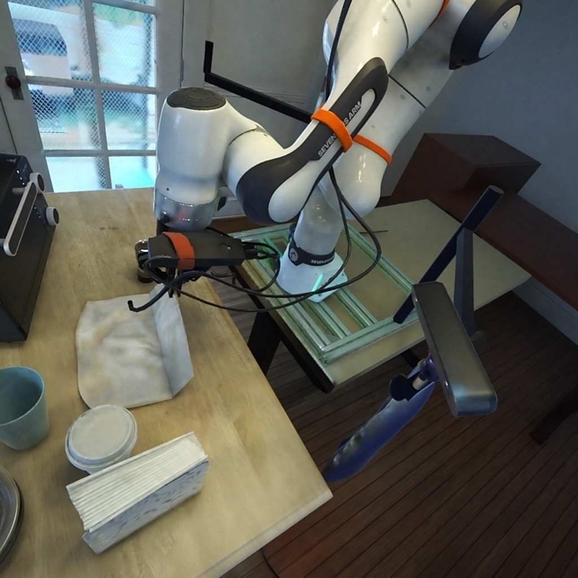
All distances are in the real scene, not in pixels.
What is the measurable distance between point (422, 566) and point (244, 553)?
1243 mm

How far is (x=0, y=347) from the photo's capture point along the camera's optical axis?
63.8 cm

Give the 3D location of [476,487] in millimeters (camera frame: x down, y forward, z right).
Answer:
(960, 1643, 903)

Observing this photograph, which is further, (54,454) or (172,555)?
(54,454)

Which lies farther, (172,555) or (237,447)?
(237,447)

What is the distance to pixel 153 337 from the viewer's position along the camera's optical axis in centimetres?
73.0

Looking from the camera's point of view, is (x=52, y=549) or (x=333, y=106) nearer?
(x=333, y=106)

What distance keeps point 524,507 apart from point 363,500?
838 mm

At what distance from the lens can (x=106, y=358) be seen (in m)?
0.675

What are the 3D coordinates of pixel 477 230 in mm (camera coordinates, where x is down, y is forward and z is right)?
(-321, 1870, 1037)

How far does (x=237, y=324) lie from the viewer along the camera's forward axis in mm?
1951

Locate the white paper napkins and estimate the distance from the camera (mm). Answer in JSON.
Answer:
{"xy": [132, 483], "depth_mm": 397}

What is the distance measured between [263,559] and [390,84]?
4.975ft

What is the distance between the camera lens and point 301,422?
164.1 centimetres

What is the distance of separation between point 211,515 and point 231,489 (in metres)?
0.047

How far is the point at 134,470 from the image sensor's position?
1.334ft

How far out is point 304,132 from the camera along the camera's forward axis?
0.433 m

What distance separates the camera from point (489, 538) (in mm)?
1498

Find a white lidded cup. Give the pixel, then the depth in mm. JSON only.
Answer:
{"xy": [100, 431], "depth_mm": 474}
